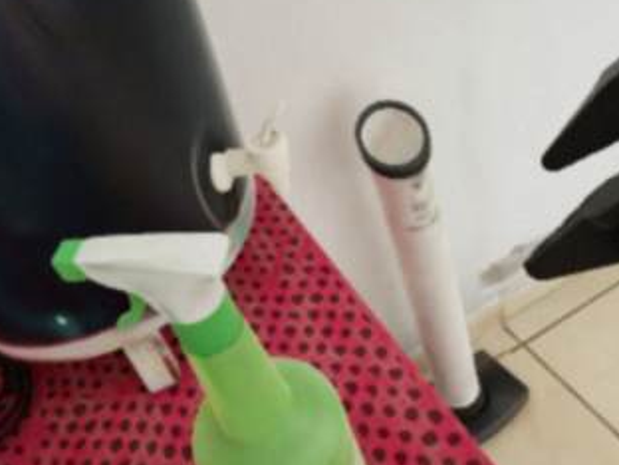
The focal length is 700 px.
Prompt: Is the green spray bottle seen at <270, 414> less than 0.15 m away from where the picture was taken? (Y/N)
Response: N

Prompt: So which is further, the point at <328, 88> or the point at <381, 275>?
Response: point at <381, 275>

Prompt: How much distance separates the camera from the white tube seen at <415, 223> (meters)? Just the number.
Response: 0.878

